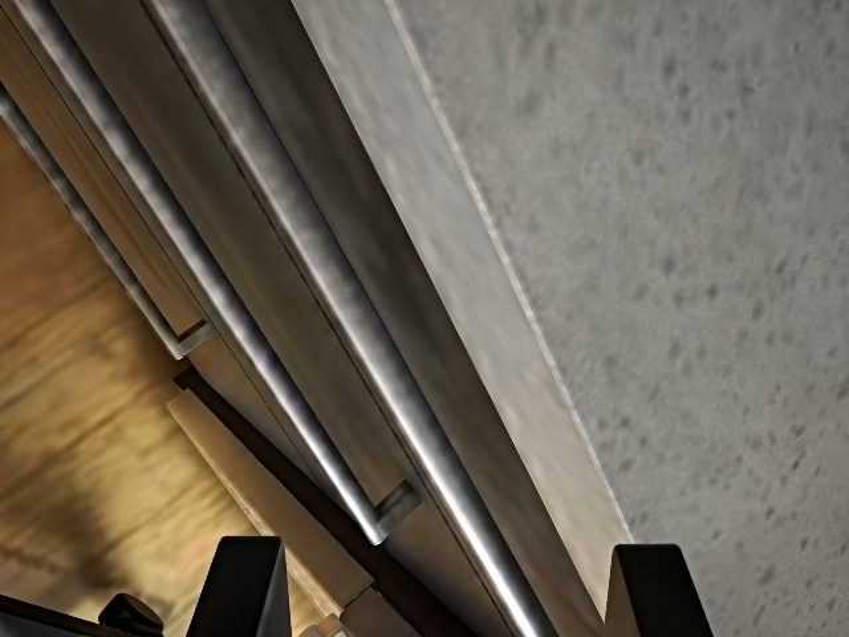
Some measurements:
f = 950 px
depth of the point at (667, 230): 19 cm
the point at (787, 487) along-axis offset from the fingertips: 11 cm
the point at (667, 230) L/R of the fingertips: right
sideways offset of the point at (787, 487) from fingertips: right: 9 cm
depth of the point at (410, 438): 27 cm
